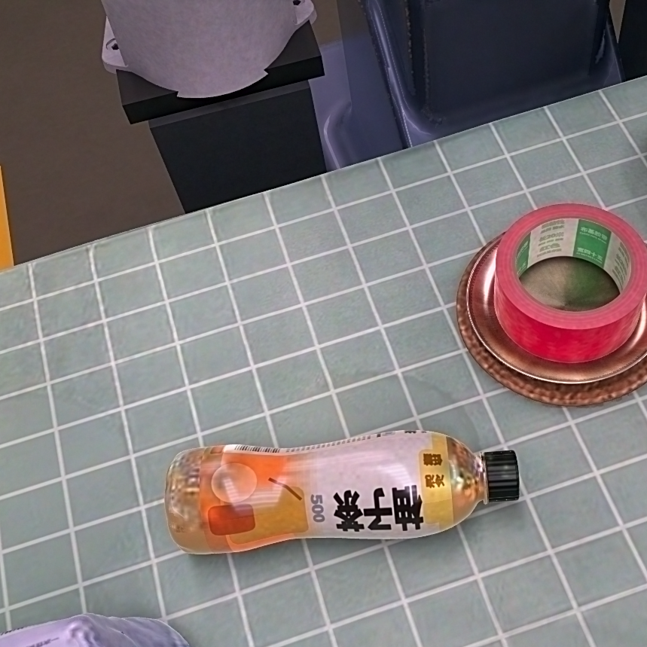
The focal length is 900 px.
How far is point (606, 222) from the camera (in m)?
0.609
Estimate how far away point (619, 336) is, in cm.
59.5
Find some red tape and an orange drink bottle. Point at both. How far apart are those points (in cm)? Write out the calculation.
Red tape: pixel (561, 226), depth ≈ 62.0 cm
Orange drink bottle: pixel (332, 500), depth ≈ 52.1 cm
Gap across the image ≈ 23.2 cm
Depth gap = 62.0 - 52.1 = 9.9 cm
Distance = √(gap across the image² + depth gap²) = √(23.2² + 9.9²) = 25.2 cm
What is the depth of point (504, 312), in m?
0.606
